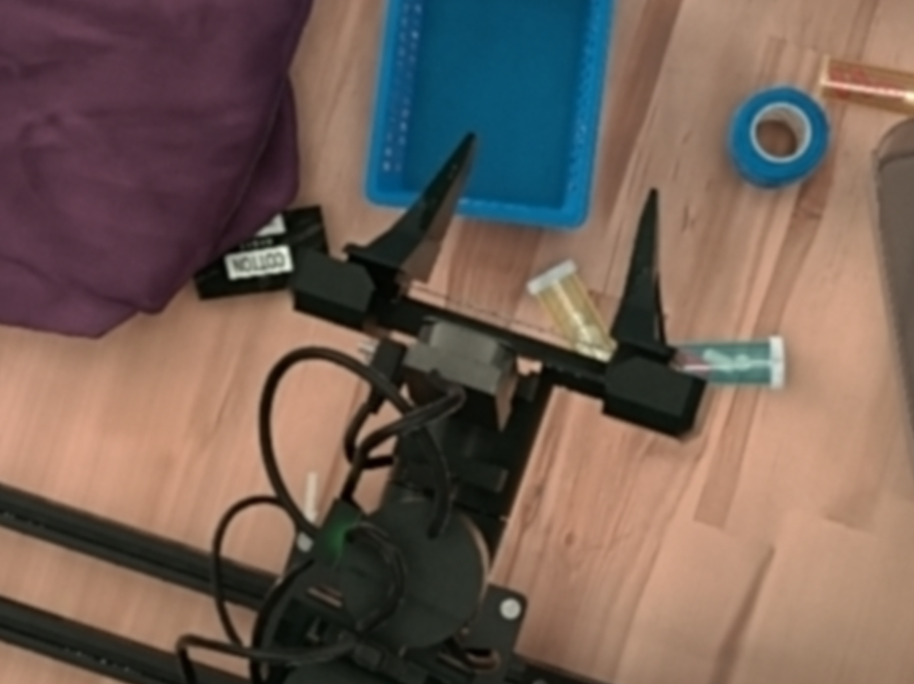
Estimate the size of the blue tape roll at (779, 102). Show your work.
Physical size ≈ 5.6 cm
Edge pixels: (739, 176), (813, 101)
Apparent size = √((813 − 739)² + (176 − 101)²) = 105 px
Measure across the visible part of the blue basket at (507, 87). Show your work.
Physical size ≈ 11.2 cm
Edge pixels: (382, 50), (605, 77)
Apparent size = √((605 − 382)² + (77 − 50)²) = 225 px
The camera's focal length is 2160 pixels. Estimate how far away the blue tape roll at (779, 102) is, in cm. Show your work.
Depth = focal length × physical size ÷ apparent size = 2160 × 5.6 ÷ 105 = 115.2 cm
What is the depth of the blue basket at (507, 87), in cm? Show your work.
Depth = focal length × physical size ÷ apparent size = 2160 × 11.2 ÷ 225 = 107.5 cm
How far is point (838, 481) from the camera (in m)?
1.115
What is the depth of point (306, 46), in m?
1.145
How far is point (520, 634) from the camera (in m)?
1.120
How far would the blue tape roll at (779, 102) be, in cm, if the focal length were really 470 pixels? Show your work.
Depth = focal length × physical size ÷ apparent size = 470 × 5.6 ÷ 105 = 25.1 cm
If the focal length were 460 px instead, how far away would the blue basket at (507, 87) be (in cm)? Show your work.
Depth = focal length × physical size ÷ apparent size = 460 × 11.2 ÷ 225 = 22.9 cm
